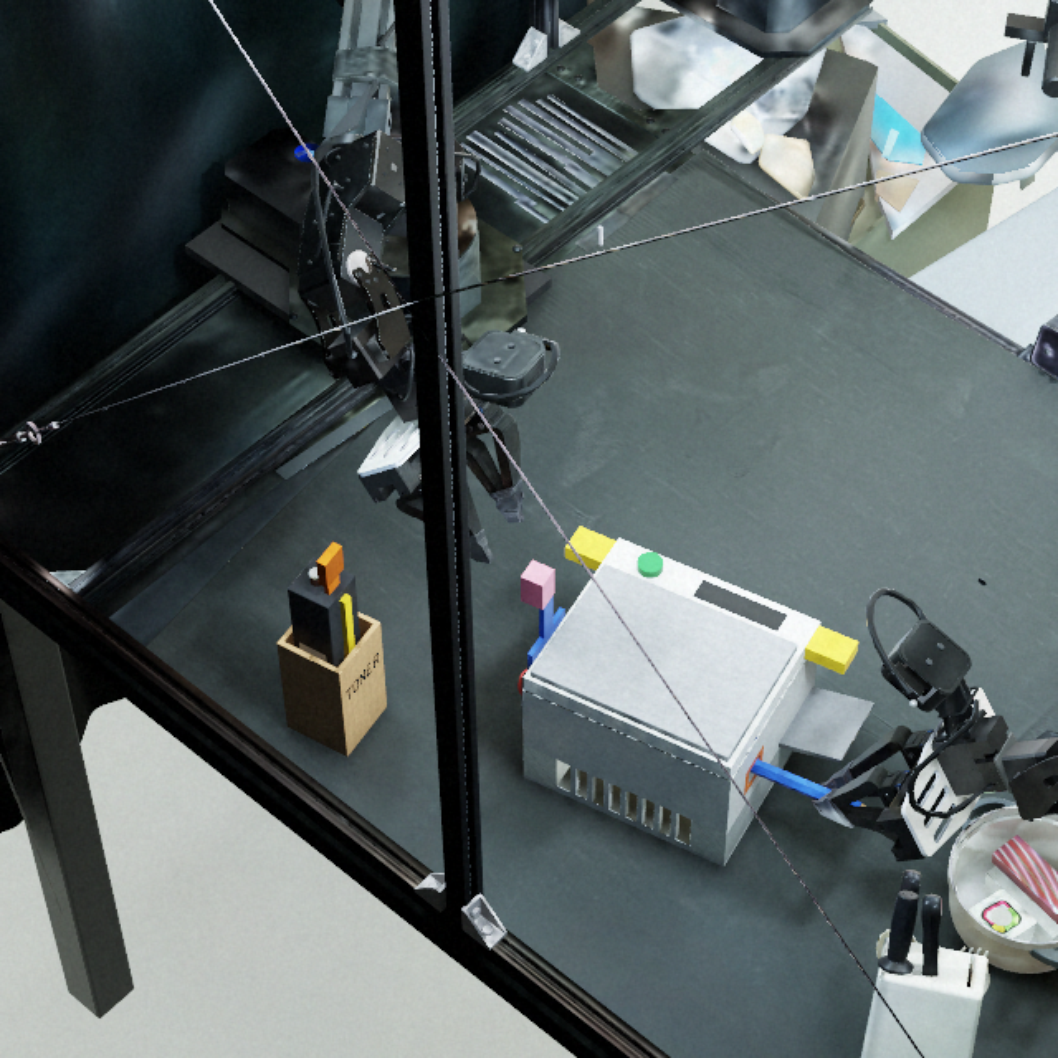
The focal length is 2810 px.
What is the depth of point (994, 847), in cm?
207.6
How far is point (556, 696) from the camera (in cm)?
203.6
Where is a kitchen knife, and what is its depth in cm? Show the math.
Pixel: (929, 934)
Edge pixels: (931, 894), (931, 976)
Apparent size = 976 - 894 = 82 px
Real size ≈ 5.6 cm
Distance = focal length * real size / apparent size = 2810 * 5.6 / 82 = 191.9 cm
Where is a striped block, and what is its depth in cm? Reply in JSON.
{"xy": [1017, 863], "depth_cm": 204.3}
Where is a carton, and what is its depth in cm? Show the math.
Pixel: (308, 690)
Edge pixels: (282, 693), (384, 681)
Apparent size = sqrt((384 - 282)^2 + (693 - 681)^2) = 103 px
Real size ≈ 7.9 cm
Distance = focal length * real size / apparent size = 2810 * 7.9 / 103 = 215.5 cm
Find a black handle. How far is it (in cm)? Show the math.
Pixel: (901, 910)
Edge pixels: (895, 974), (901, 891)
Apparent size = sqrt((901 - 895)^2 + (974 - 891)^2) = 83 px
Real size ≈ 5.7 cm
Distance = focal length * real size / apparent size = 2810 * 5.7 / 83 = 193.0 cm
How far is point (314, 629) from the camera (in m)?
2.065
